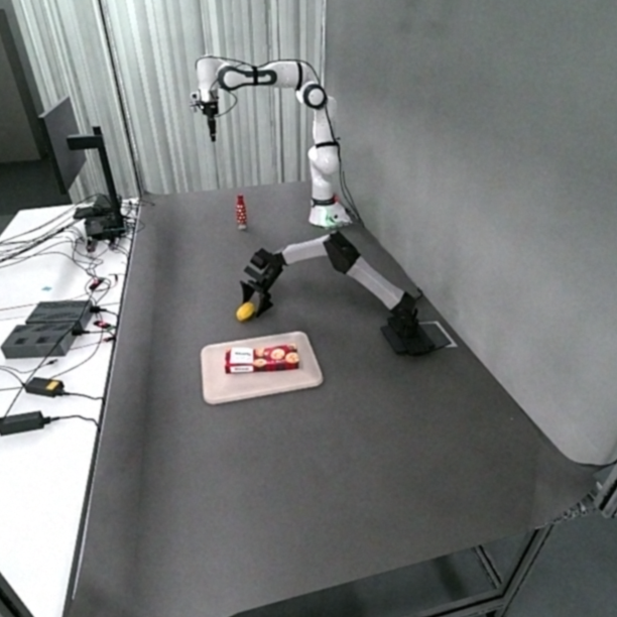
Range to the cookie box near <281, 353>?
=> 1.41 m
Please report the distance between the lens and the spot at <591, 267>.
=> 0.98 m
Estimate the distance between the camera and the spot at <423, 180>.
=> 1.63 m
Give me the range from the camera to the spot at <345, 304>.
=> 1.74 m
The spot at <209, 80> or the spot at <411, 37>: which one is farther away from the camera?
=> The spot at <209, 80>
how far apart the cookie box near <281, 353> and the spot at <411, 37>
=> 1.23 m
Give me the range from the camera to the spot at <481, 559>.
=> 1.55 m
